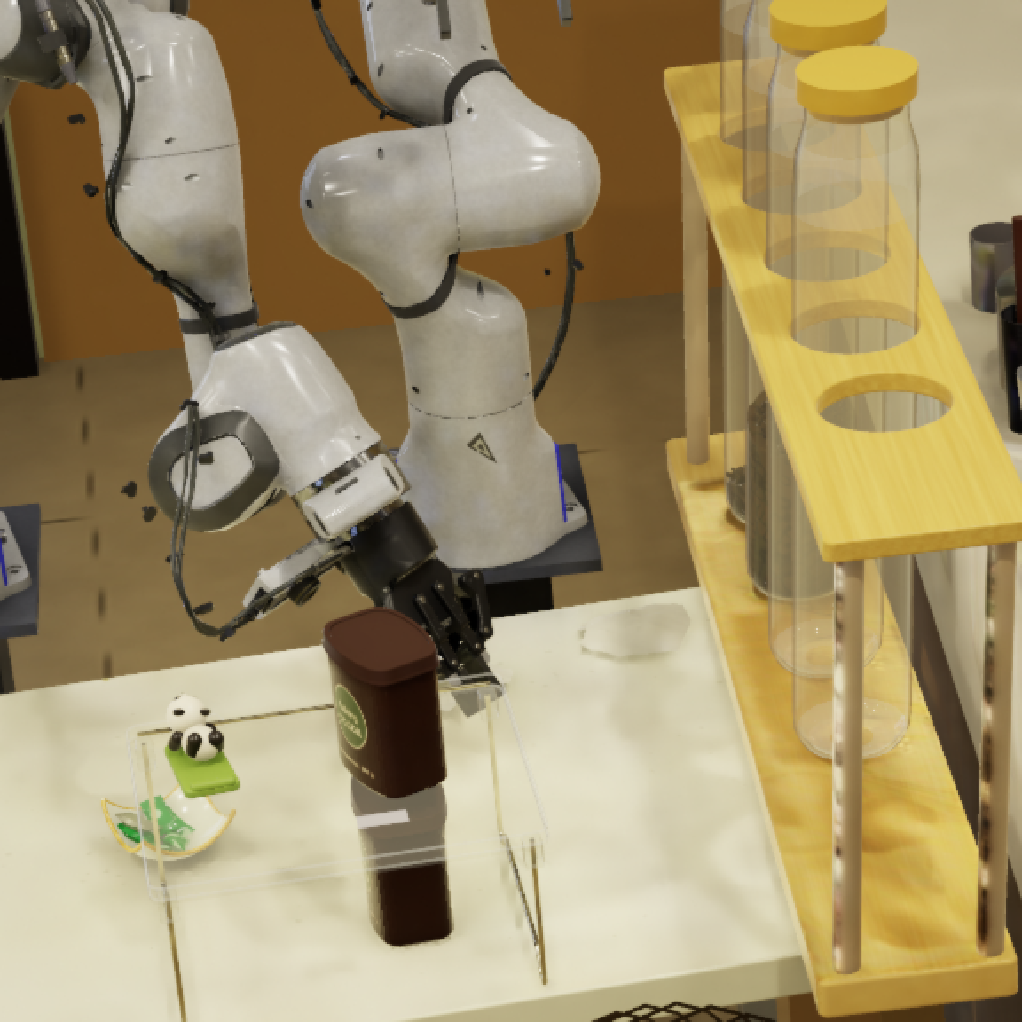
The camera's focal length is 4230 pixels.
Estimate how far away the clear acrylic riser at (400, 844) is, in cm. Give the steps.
Physical span ~ 29.6 cm
Edges: (147, 881), (548, 823)
Span in the image = sqrt((548 - 147)**2 + (881 - 823)**2) = 405 px
Depth = focal length * physical span / span in the image = 4230 * 29.6 / 405 = 309.2 cm
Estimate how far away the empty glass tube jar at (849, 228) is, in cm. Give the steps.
Physical span ~ 9.4 cm
Edges: (791, 228), (919, 228)
Span in the image = 919 - 791 = 128 px
Depth = focal length * physical span / span in the image = 4230 * 9.4 / 128 = 310.6 cm
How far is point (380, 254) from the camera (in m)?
3.607
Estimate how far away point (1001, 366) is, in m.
3.451
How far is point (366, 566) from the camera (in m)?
3.396
